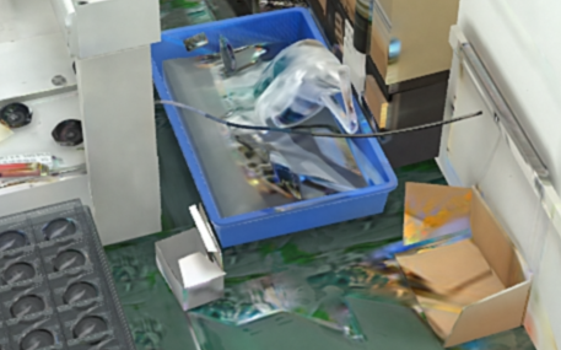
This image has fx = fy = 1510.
Which of pixel (87,112) and pixel (301,109) is at the greater distance from the camera?
Pixel (301,109) sits farther back.
The blue bin seen at (262,219) is how far from pixel (208,76), in m?
Straight line: 0.34 meters.
If I'm looking through this camera, how far away is the blue bin seen at (262,219), in m?
It's roughly 2.26 meters from the lens.
Camera distance of the open carton seen at (489,291), in m?
Looks like 2.26 meters.
Could you check which is nearer to the camera, pixel (150,101) or pixel (208,76)?
Pixel (150,101) is closest.
Range to pixel (521,302), in m?
It's 2.17 meters away.
Give the depth of pixel (107,143) relative to the camera. Measure in m.
Approximately 2.14 meters.
